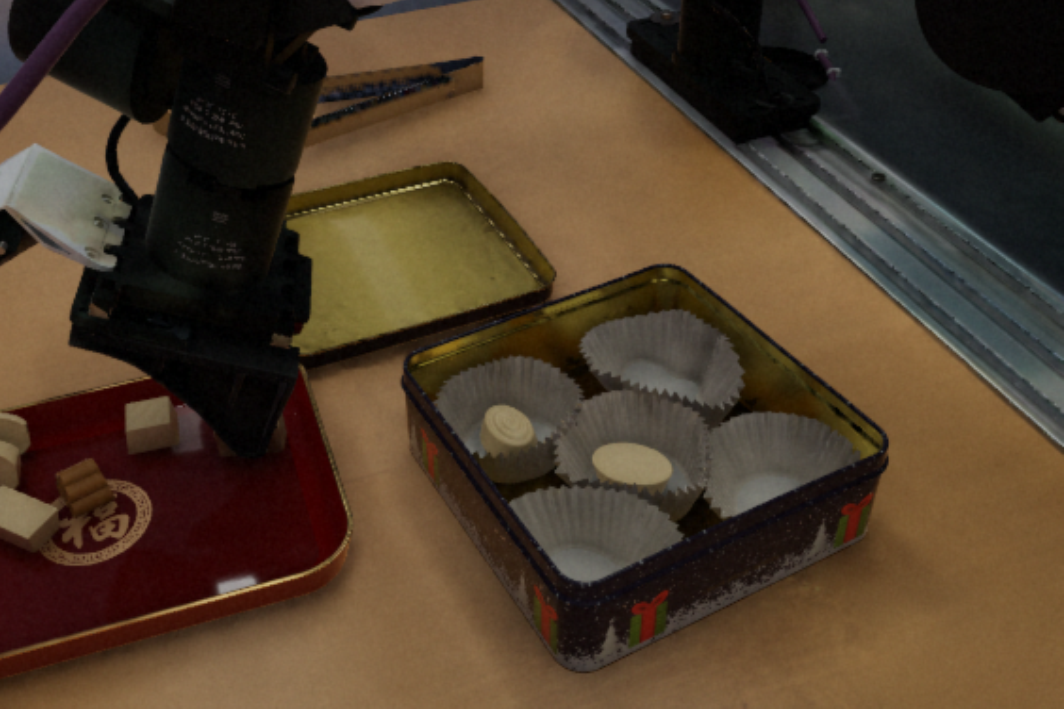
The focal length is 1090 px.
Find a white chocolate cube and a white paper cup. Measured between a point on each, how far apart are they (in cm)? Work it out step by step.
White chocolate cube: at (157, 430), depth ≈ 56.8 cm
White paper cup: at (634, 349), depth ≈ 60.7 cm
Gap across the image ≈ 25.8 cm
Depth gap = 60.7 − 56.8 = 3.9 cm
Distance = √(gap across the image² + depth gap²) = √(25.8² + 3.9²) = 26.1 cm
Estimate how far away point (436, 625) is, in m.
0.481
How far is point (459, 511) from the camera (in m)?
0.522
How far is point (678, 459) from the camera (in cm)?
54.4
